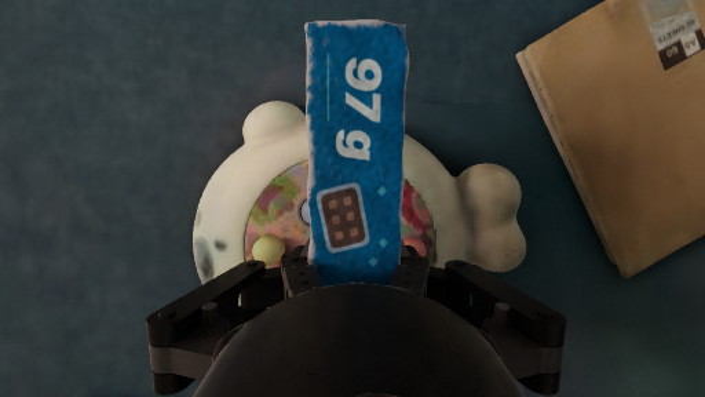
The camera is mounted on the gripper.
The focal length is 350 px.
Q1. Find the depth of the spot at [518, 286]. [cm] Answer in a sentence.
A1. The spot at [518, 286] has a depth from the camera of 31.3 centimetres.

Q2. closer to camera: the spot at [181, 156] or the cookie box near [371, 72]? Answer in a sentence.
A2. Between the spot at [181, 156] and the cookie box near [371, 72], the one closer to the camera is the cookie box near [371, 72].

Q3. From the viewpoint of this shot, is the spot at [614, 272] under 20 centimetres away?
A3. no

